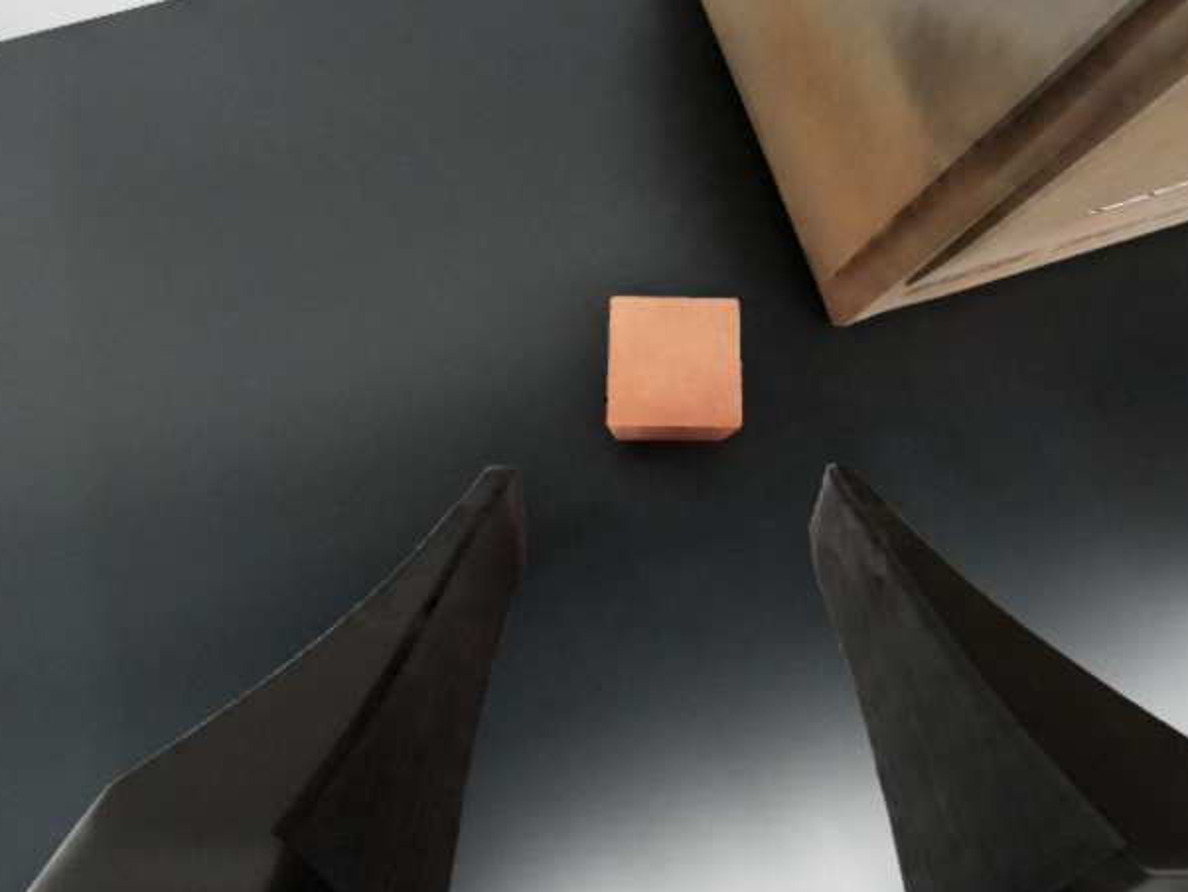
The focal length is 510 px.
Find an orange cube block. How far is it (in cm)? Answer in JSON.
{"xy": [673, 399], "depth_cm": 12.9}
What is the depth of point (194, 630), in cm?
14.9
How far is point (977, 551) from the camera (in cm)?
15.5
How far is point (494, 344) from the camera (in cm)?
16.9
